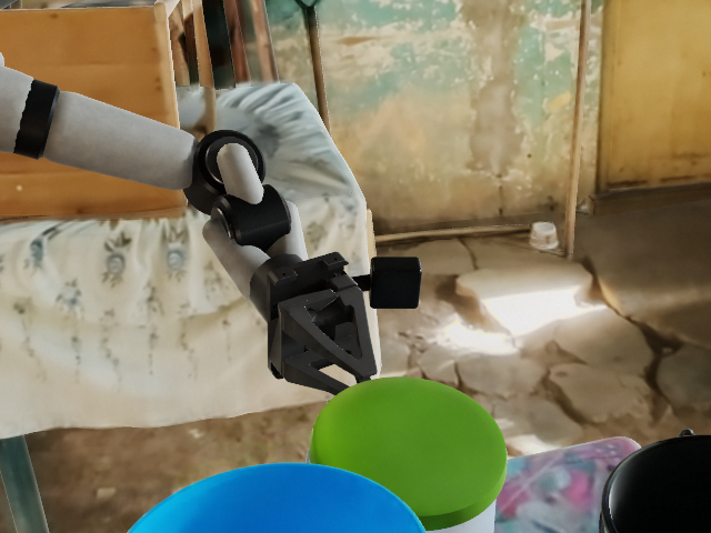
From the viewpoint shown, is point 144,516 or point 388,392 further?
point 388,392

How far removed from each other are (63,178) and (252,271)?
3.329 ft

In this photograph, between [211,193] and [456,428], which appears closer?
[456,428]

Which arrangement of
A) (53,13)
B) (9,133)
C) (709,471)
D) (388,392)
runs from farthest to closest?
(53,13)
(9,133)
(388,392)
(709,471)

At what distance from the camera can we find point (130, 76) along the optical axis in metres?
1.64

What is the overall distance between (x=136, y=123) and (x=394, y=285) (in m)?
0.26

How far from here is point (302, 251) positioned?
2.618 feet

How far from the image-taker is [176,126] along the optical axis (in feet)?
5.51

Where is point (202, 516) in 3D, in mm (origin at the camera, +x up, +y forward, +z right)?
(-156, 588, -95)

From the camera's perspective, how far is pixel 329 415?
0.66 meters

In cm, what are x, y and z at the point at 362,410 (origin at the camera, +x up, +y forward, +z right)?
(-10.2, 66.8, 0.5)

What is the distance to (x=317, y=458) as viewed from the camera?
0.63m

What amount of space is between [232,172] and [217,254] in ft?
0.23

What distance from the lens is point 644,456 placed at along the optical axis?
0.61 metres

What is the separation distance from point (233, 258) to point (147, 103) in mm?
964

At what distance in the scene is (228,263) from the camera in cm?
78.1

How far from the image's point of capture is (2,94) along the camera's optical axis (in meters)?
0.75

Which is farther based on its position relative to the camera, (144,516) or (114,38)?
(114,38)

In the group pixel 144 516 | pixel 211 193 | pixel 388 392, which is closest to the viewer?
pixel 144 516

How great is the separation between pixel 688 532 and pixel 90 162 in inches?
21.42

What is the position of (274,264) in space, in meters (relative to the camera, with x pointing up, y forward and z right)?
(0.001, 0.765, -0.065)

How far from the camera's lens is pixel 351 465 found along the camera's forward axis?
2.045 feet

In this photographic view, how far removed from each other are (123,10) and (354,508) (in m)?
1.25
